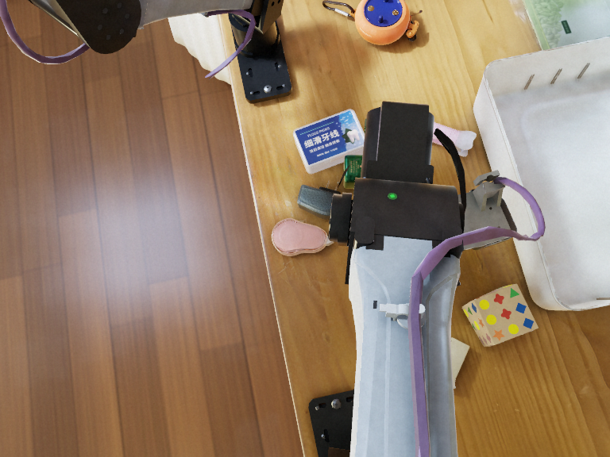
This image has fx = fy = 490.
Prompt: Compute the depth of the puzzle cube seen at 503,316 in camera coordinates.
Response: roughly 572 millimeters

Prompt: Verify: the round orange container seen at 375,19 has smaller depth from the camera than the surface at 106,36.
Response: no

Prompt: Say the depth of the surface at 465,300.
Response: roughly 634 millimeters

